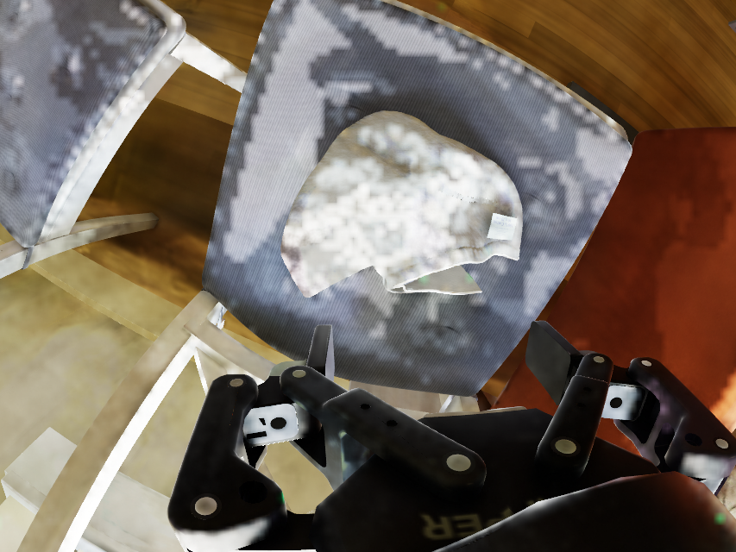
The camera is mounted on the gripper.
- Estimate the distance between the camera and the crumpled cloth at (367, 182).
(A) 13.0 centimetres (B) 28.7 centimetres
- (B)
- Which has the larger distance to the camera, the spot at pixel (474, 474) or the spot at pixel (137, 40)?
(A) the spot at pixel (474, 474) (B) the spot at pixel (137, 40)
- (B)
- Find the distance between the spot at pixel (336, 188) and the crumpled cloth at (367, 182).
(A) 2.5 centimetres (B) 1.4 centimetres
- (A)
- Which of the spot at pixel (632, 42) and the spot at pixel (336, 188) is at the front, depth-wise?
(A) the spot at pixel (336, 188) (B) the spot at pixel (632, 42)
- (A)
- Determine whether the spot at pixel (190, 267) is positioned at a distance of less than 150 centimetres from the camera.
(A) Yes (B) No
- (A)
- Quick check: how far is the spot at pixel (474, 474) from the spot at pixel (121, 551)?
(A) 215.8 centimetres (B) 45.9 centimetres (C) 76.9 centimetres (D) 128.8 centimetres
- (B)
